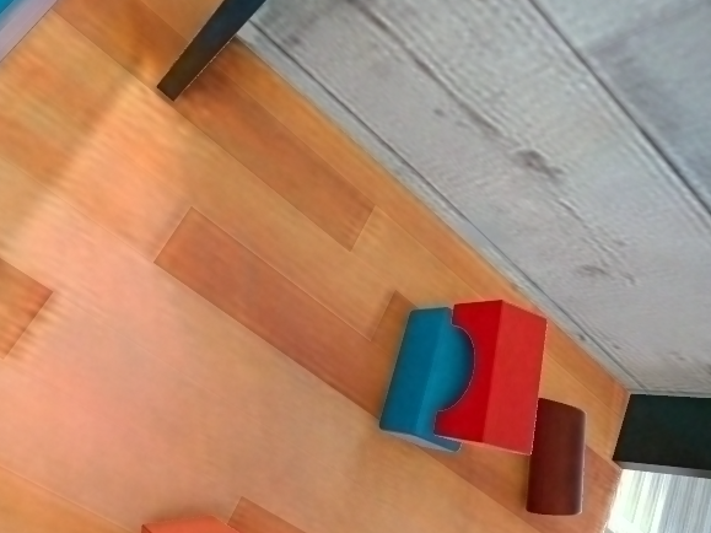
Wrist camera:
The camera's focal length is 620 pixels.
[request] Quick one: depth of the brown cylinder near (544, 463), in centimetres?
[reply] I'd say 32.9 cm.
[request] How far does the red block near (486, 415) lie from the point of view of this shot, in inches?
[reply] Around 10.0 in.
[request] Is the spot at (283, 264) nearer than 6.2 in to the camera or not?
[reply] Nope
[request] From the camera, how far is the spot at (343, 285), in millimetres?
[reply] About 293 mm.
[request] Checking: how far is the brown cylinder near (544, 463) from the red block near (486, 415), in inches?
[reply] About 3.8 in, straight-line.
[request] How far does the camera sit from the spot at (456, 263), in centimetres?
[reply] About 33.5 cm.
